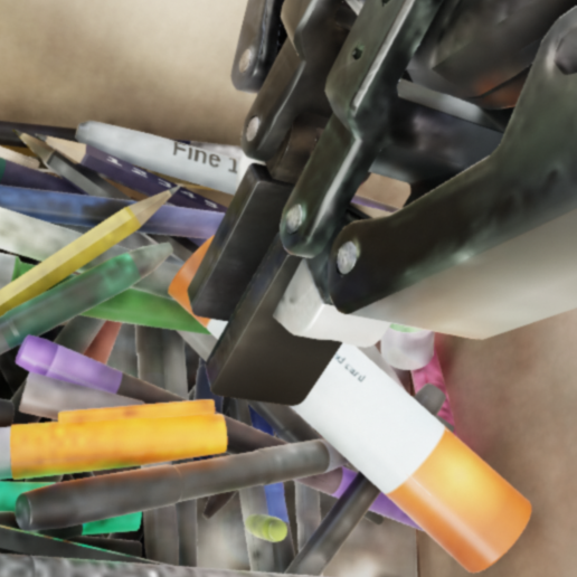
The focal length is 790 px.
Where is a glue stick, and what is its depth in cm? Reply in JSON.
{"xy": [460, 484], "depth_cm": 19.4}
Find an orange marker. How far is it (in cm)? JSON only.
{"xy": [56, 455], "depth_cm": 18.0}
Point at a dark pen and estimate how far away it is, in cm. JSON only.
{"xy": [121, 493], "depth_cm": 16.6}
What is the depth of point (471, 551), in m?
0.194
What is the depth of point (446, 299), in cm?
10.7
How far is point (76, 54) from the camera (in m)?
0.250
